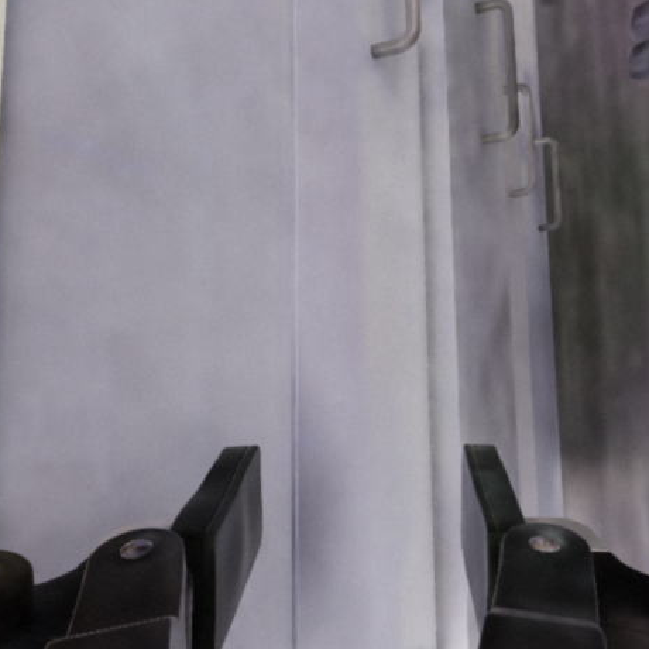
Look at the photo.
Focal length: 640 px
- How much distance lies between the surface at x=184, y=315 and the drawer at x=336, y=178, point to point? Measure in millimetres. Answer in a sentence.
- The surface at x=184, y=315 and the drawer at x=336, y=178 are 115 mm apart.
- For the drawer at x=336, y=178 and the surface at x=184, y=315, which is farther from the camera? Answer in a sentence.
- Given the drawer at x=336, y=178 and the surface at x=184, y=315, the farther one from the lens is the drawer at x=336, y=178.
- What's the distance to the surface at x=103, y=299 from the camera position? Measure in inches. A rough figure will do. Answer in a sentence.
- In camera coordinates, the surface at x=103, y=299 has a depth of 7 in.
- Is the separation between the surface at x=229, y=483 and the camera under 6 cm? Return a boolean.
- false
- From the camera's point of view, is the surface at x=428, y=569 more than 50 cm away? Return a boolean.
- false
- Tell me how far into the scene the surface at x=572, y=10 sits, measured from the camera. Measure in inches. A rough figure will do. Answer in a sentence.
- The z-distance from the camera to the surface at x=572, y=10 is 34 in.
